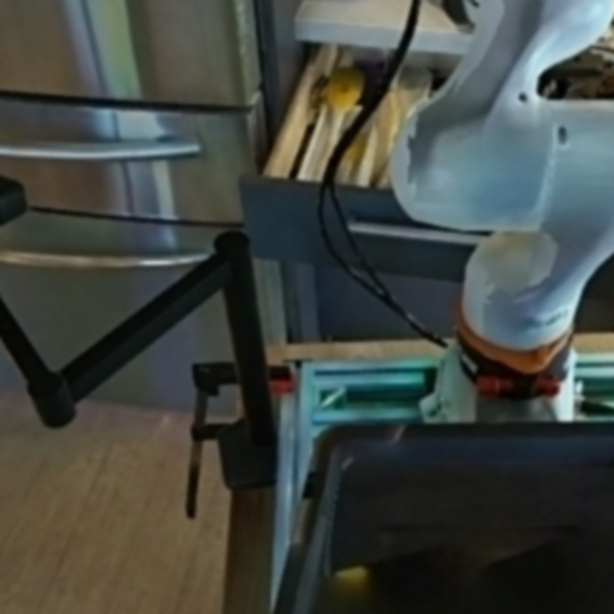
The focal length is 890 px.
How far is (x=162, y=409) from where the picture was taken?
205.6 cm

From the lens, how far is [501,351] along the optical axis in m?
0.849

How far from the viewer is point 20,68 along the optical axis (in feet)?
4.815

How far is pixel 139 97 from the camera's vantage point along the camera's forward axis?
57.54 inches

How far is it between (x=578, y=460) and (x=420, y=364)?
0.994 feet

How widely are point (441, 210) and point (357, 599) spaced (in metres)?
0.330

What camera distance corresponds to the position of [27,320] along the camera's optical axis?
1930 mm

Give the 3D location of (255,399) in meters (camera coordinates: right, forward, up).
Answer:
(-0.056, 0.953, -0.102)

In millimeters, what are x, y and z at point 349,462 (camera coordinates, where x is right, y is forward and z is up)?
(39, 804, -145)

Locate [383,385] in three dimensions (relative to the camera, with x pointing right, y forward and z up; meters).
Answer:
(0.092, 1.050, -0.096)

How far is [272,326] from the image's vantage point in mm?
1797

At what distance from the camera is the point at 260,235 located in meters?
1.400

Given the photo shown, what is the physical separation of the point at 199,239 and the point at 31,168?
1.028ft

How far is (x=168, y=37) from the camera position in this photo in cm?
137.9

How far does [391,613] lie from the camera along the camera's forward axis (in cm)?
69.8
